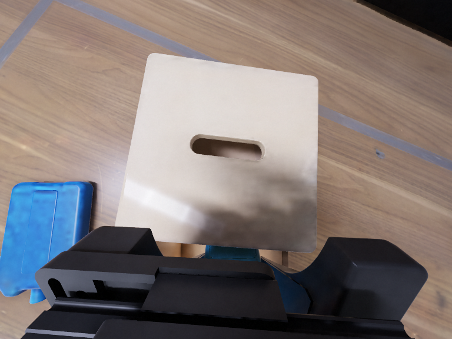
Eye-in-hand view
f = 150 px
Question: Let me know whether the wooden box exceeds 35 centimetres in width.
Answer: No.

